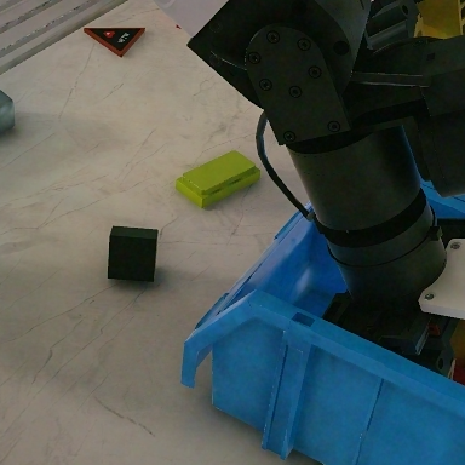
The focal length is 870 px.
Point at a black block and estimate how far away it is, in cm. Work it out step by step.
Pixel: (126, 262)
Opposite edges: (130, 279), (134, 227)
Apparent span = sqrt((134 - 130)^2 + (279 - 227)^2) = 52 px
Physical span: about 3.6 cm
Distance = focal length * physical span / apparent span = 870 * 3.6 / 52 = 60.2 cm
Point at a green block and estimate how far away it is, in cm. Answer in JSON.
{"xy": [200, 184], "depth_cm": 67.2}
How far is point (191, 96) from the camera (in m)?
0.795
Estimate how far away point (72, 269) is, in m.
0.605
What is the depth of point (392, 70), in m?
0.401
